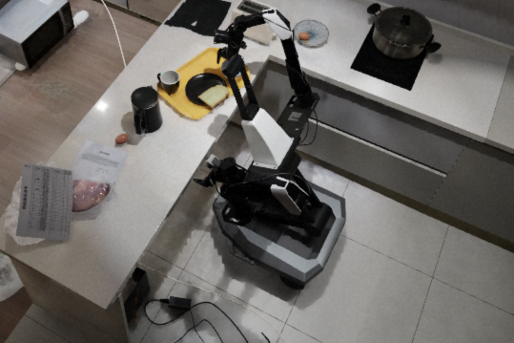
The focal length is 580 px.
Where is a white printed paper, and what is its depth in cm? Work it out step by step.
Location: (106, 160)
Edge pixels: (75, 158), (120, 171)
Size in the image = sqrt((120 - 75)^2 + (171 - 158)^2) = 47 px
Actual size: about 21.1 cm
Depth = focal length * actual size / size in the image = 580 * 21.1 / 47 = 260.4 cm
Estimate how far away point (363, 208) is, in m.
3.35
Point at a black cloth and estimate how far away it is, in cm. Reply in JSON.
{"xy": [202, 6], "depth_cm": 314.4}
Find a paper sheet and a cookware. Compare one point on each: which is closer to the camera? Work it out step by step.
Paper sheet: at (36, 199), depth: about 230.1 cm
Cookware: at (399, 28), depth: about 285.1 cm
Comparison: 230.1 < 285.1
Answer: paper sheet
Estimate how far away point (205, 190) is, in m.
3.42
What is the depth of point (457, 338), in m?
2.92
